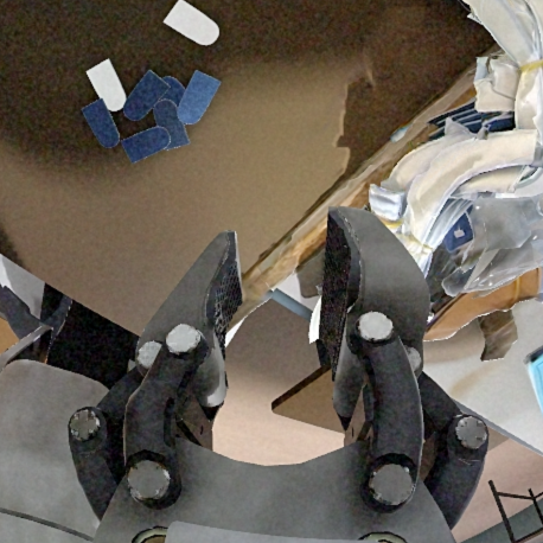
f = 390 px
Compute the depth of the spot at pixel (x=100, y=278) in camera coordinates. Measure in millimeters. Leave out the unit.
334
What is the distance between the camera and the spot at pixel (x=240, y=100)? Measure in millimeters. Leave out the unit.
252
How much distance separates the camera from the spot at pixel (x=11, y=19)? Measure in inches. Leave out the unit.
7.7
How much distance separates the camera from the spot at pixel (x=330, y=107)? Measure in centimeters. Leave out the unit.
25.8
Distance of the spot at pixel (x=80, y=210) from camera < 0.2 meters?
no
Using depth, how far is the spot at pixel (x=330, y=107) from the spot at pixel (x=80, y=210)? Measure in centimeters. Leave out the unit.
21.2
